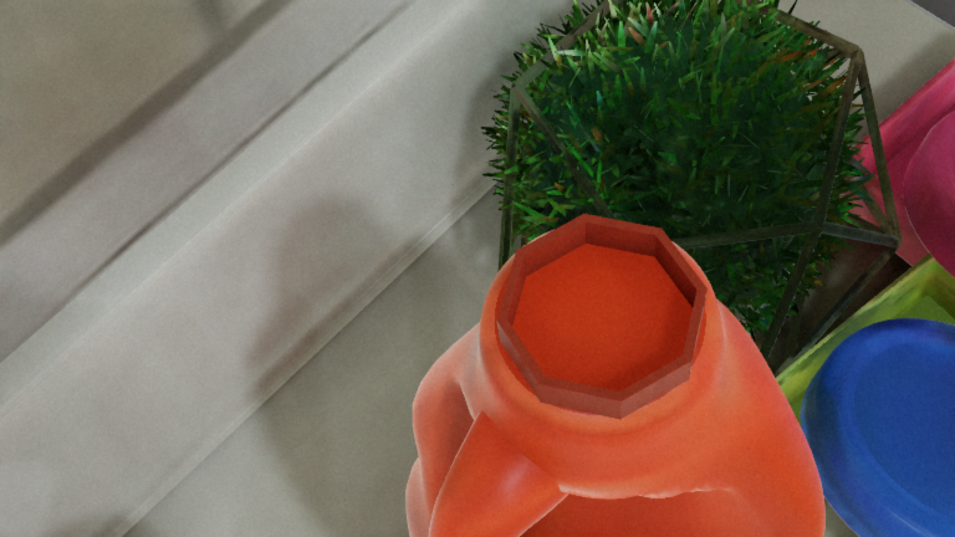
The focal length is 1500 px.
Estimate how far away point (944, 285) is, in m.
0.472
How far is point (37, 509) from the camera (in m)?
0.426
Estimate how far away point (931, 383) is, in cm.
43.7
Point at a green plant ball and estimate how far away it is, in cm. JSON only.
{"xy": [735, 110], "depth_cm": 41.8}
